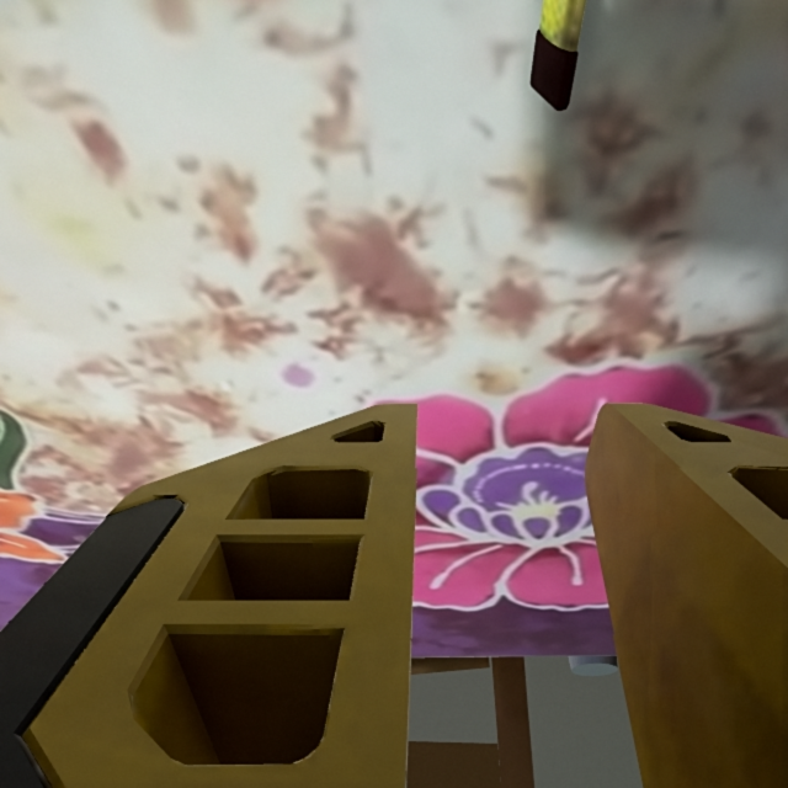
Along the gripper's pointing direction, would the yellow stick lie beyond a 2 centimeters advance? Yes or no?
yes
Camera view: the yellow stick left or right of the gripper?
Right.
